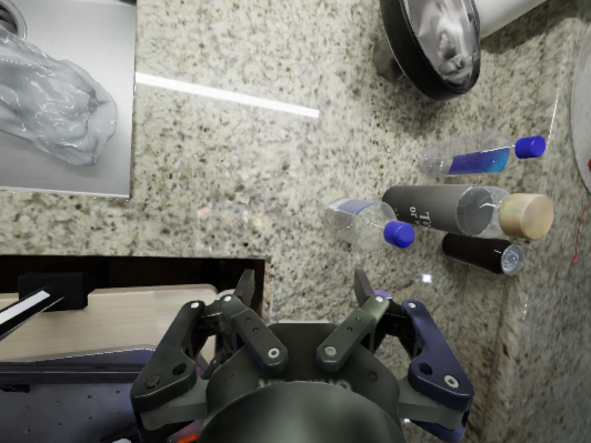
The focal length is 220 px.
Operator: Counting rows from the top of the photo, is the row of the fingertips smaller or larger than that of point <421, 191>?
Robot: The row number is larger for the fingertips.
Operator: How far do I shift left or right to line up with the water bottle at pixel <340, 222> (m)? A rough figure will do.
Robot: Close to 0.05 m right.
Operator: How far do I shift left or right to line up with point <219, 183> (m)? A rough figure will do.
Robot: Close to 0.14 m left.
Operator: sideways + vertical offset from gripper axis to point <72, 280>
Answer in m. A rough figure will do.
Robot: It's 0.37 m left and 0.09 m down.
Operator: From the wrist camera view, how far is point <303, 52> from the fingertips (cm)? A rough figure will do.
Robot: Roughly 36 cm.
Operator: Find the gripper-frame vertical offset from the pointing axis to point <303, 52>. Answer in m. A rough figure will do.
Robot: It's 0.27 m up.
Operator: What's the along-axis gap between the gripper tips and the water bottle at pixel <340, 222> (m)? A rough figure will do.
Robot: 0.13 m ahead.
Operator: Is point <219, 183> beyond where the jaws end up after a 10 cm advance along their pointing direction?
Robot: Yes.
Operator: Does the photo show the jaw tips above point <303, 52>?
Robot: No.
